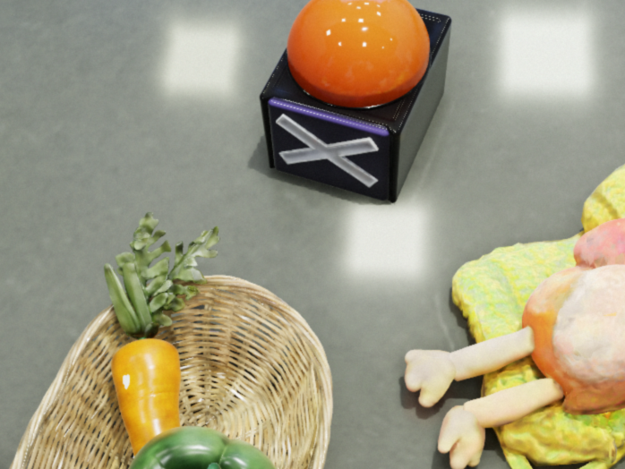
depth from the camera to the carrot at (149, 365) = 618 millimeters
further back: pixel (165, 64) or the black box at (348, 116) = pixel (165, 64)
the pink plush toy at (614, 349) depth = 590 millimeters
